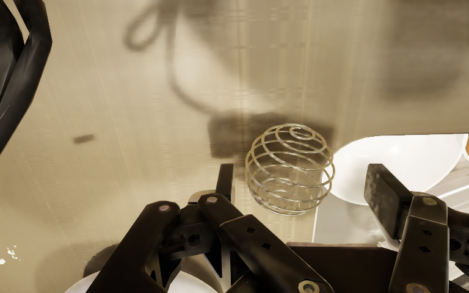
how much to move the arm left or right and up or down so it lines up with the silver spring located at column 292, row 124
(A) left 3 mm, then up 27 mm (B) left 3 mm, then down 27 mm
A
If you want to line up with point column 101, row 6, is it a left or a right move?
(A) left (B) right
A
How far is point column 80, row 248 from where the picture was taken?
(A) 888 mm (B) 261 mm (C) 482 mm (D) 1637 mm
B
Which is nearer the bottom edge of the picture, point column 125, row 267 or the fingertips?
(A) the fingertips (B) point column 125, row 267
B
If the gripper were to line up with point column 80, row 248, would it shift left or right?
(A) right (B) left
B
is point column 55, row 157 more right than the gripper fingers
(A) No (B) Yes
A
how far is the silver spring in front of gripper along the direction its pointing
8 mm
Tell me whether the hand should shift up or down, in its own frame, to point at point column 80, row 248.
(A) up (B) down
B
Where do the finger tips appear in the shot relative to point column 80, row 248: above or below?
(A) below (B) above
B
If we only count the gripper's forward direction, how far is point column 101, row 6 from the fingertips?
12 mm
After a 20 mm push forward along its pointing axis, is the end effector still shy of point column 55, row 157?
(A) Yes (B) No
A
